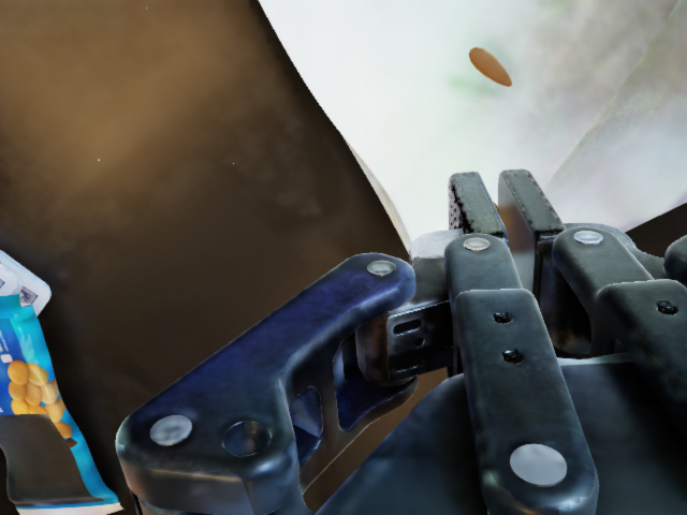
Tell me the distance between the brown seed @ column 481, row 56 and the point at column 217, row 71. In inches, please. Digits only.
3.6

Tell me the distance between the point at column 557, row 101 and the point at column 459, row 470. In inches, please. Digits only.
6.6

Tell me the distance between the point at column 516, row 502 and the playing card @ column 40, row 291. In inches, please. Digits only.
9.8

Tell me the distance between the point at column 374, row 374 and the point at column 167, row 473. In inches, please. Digits only.
2.0

Which of these is closer to the viewer: the brown seed @ column 481, row 56 or the playing card @ column 40, row 291?
brown seed

The point at column 115, row 71 further away than the point at column 516, row 502? Answer yes or no.
yes

